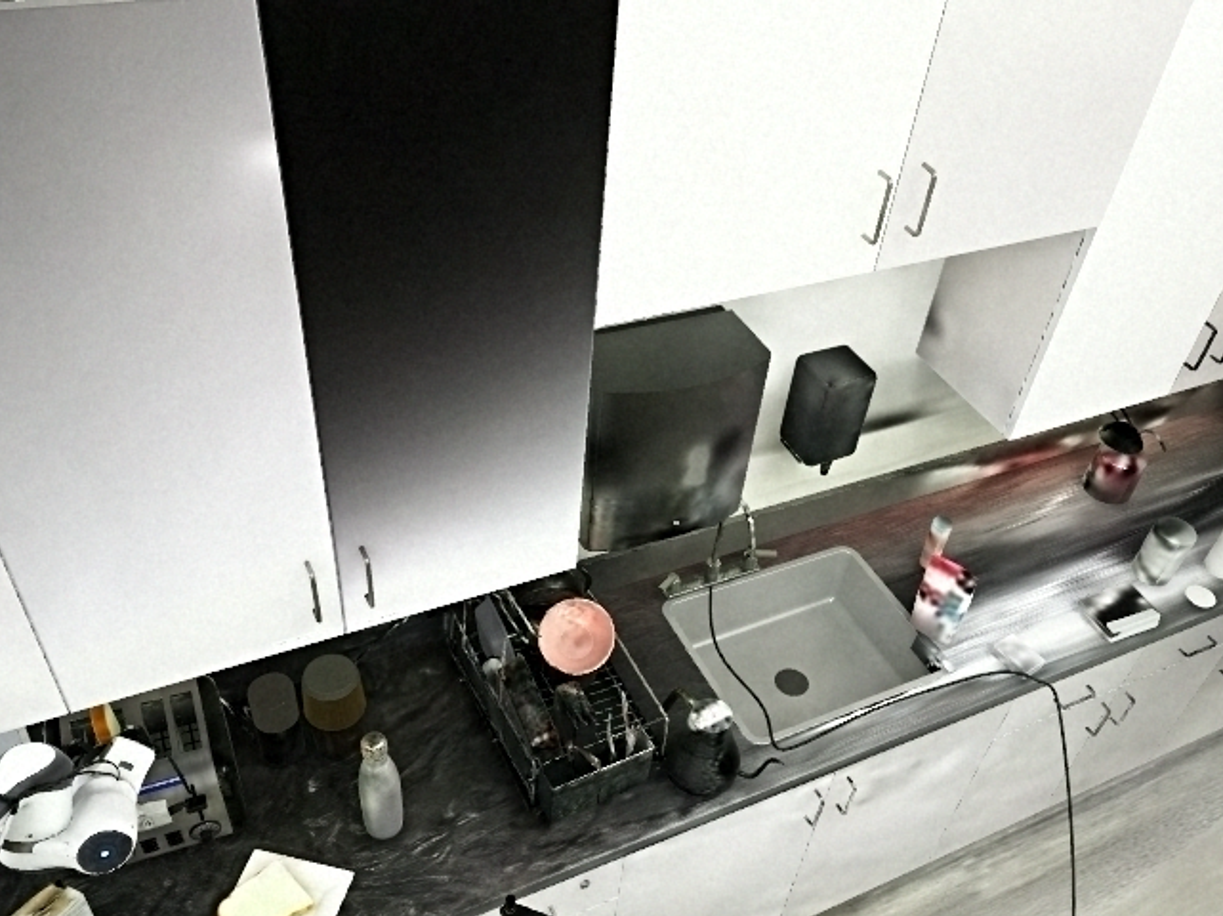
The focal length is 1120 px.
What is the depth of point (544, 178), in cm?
137.2
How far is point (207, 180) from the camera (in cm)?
118.7
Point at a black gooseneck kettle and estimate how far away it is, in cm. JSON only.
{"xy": [708, 749], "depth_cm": 207.6}
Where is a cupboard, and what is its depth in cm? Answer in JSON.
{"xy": [399, 313], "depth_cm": 140.7}
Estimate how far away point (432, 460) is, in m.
1.596
